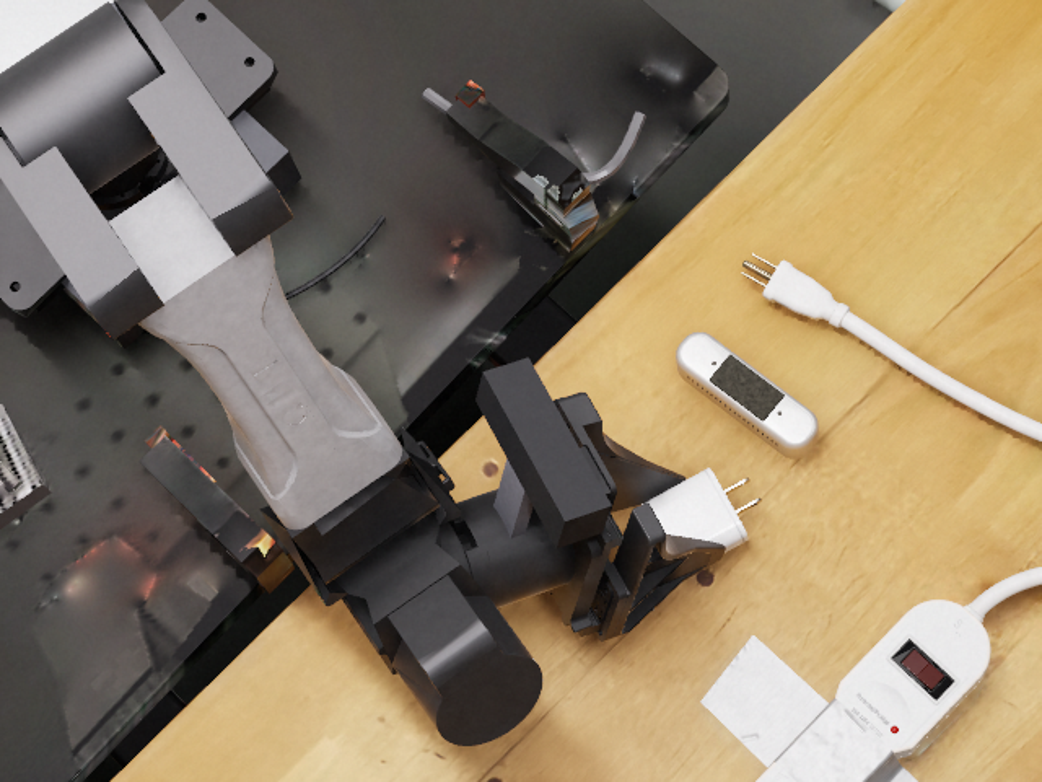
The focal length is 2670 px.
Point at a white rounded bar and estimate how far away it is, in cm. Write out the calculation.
Location: (788, 430)
Endpoints: (679, 344), (814, 446)
Size in pixels = sqrt((814 - 679)**2 + (446 - 344)**2) = 169 px
Actual size ~ 9.2 cm
Distance = focal length * actual size / size in pixels = 2670 * 9.2 / 169 = 145.3 cm
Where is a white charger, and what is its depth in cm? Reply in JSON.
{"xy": [692, 497], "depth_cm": 142.1}
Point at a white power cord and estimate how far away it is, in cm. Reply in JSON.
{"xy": [811, 294], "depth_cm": 145.5}
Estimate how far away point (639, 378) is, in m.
1.472
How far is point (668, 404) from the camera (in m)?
1.466
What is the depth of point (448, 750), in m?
1.424
